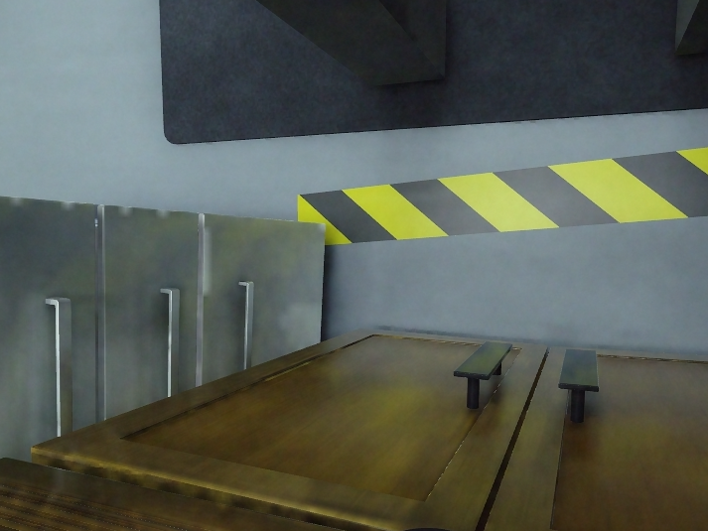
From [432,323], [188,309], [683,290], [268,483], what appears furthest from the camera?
[432,323]

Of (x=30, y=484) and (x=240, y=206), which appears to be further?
(x=240, y=206)

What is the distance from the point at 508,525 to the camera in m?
0.255

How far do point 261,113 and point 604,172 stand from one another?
0.623 metres

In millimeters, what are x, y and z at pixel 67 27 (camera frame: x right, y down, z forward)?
(-616, -515, 1209)

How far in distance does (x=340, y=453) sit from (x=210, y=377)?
13.80 inches

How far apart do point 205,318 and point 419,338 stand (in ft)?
1.026

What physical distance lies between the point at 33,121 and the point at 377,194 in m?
0.878

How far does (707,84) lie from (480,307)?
0.459 m

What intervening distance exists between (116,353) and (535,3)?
75.2 cm

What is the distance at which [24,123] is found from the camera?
1283mm

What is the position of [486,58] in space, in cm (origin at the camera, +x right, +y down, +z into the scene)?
(21.3, -33.0, 80.7)

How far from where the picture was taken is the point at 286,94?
3.179ft

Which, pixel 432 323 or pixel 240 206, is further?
pixel 240 206

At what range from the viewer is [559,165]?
76.8cm

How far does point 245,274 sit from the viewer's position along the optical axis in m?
0.715

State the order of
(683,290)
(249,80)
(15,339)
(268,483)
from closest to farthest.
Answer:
(268,483)
(15,339)
(683,290)
(249,80)

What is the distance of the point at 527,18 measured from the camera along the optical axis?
0.777 metres

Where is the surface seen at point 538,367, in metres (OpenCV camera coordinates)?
(0.227, 0.126, 0.592)

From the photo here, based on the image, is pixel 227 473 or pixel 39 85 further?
pixel 39 85

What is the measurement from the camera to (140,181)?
44.88 inches

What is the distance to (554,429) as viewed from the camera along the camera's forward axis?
39.0cm

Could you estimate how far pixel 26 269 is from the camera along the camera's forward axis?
0.456 metres
